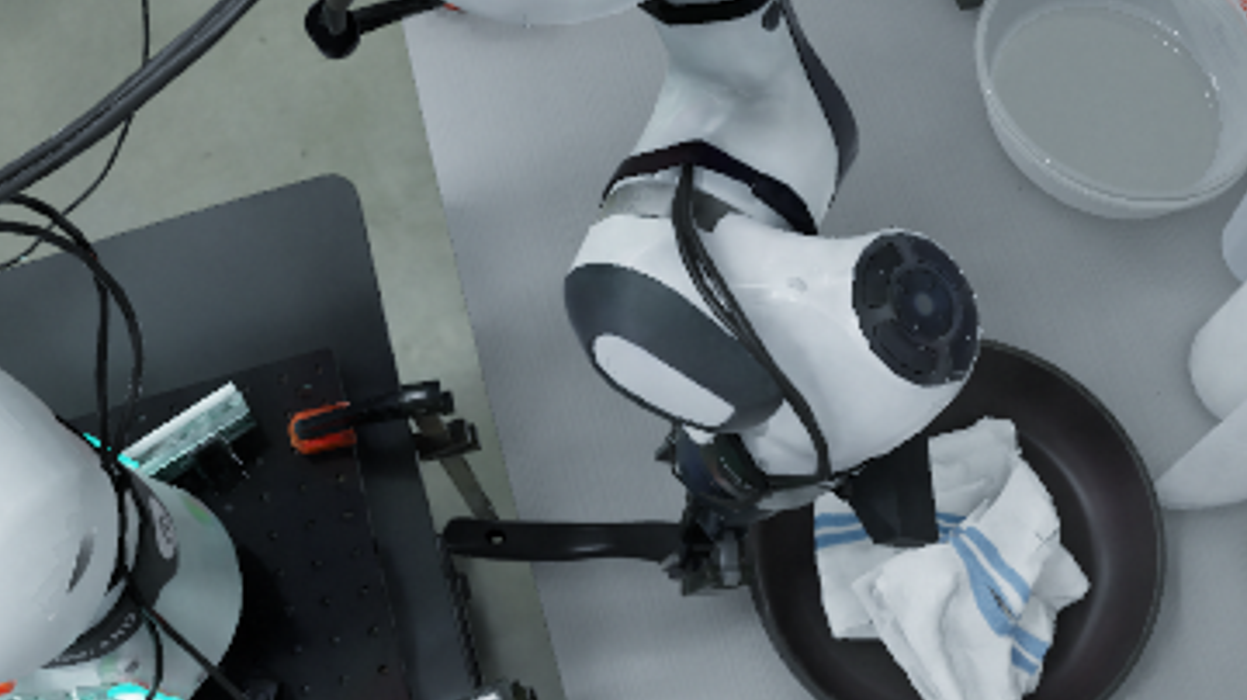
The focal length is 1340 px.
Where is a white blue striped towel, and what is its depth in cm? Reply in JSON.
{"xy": [947, 601], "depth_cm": 89.2}
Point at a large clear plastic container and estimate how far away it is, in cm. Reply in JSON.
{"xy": [1079, 109], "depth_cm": 109.9}
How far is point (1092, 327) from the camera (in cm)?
105.5
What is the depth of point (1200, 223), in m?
1.09
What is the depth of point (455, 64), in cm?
110.7
